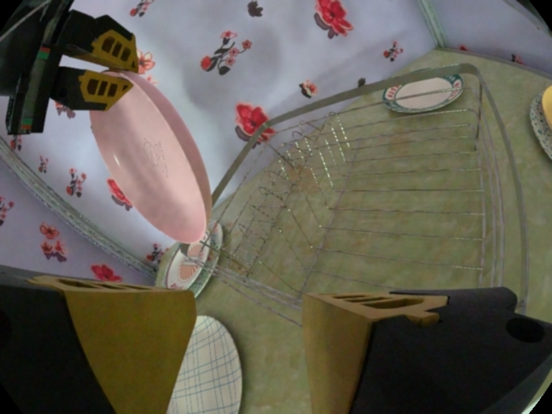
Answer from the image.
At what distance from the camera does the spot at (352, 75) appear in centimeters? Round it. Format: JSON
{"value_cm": 46}
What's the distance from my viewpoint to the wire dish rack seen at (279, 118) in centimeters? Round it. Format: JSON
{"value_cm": 41}
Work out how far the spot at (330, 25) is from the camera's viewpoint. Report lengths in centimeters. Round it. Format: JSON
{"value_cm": 39}
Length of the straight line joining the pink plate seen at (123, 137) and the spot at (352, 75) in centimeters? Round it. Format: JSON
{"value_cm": 50}
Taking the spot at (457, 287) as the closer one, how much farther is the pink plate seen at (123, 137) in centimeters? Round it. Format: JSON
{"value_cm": 6}
